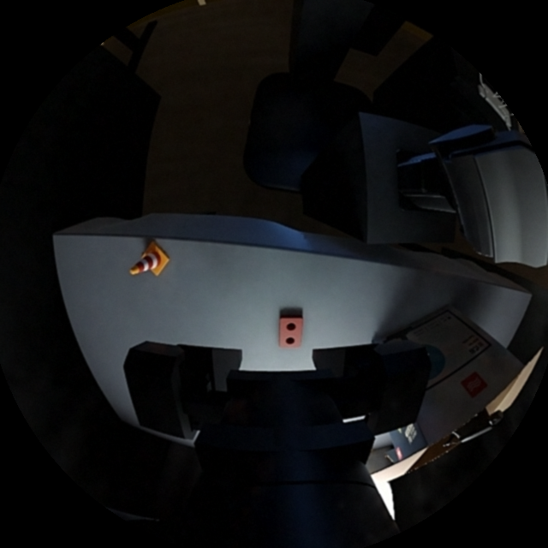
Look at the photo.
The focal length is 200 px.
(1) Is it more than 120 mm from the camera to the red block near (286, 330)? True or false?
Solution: True.
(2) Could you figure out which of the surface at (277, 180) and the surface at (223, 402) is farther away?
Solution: The surface at (277, 180).
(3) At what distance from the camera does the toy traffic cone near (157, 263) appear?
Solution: 187 mm.
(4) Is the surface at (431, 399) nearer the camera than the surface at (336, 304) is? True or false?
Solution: True.
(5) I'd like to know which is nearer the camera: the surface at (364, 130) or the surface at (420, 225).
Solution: The surface at (364, 130).
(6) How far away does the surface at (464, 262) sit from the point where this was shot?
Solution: 298 mm.
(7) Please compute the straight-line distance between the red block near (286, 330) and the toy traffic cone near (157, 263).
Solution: 159 mm.
